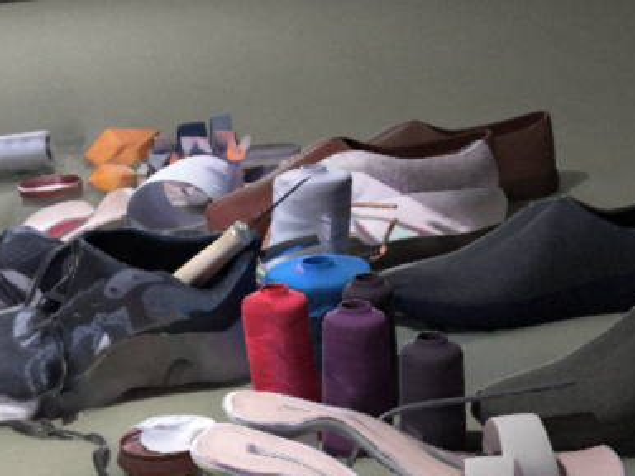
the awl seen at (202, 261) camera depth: 1.28m
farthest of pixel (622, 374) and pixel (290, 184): Pixel (290, 184)
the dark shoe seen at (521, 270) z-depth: 1.35m
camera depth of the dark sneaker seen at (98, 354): 1.26m
